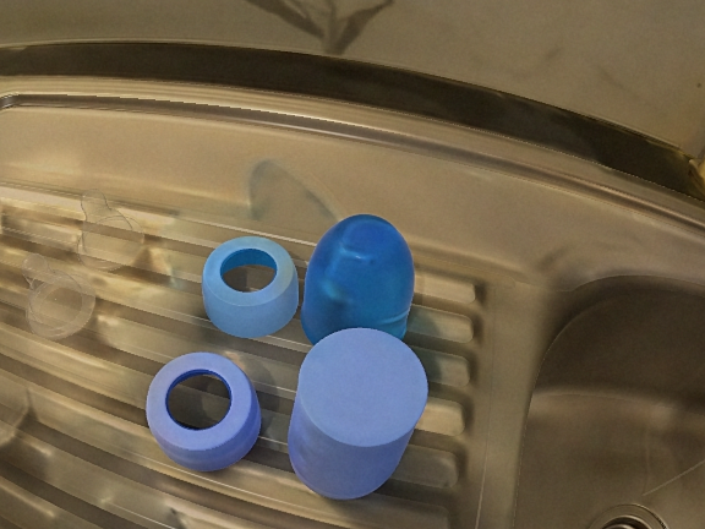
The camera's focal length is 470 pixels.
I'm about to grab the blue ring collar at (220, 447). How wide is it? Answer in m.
0.040
